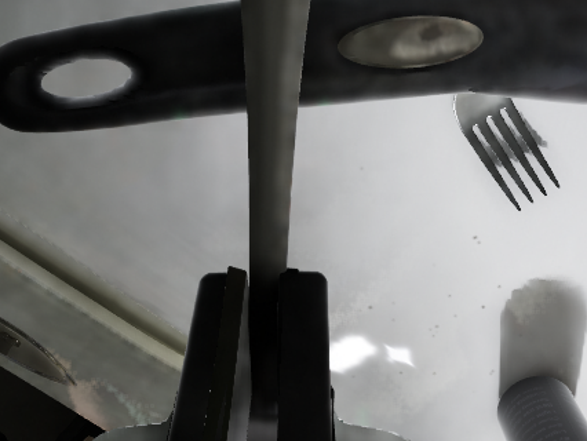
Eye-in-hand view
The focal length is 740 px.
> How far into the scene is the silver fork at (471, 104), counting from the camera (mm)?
324 millimetres.
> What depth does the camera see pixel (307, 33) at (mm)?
146 millimetres.
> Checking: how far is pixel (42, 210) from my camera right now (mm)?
342 millimetres.
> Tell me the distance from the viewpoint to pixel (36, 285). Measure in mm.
377 millimetres.
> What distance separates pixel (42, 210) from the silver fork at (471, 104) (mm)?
201 millimetres.
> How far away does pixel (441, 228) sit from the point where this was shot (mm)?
345 millimetres.
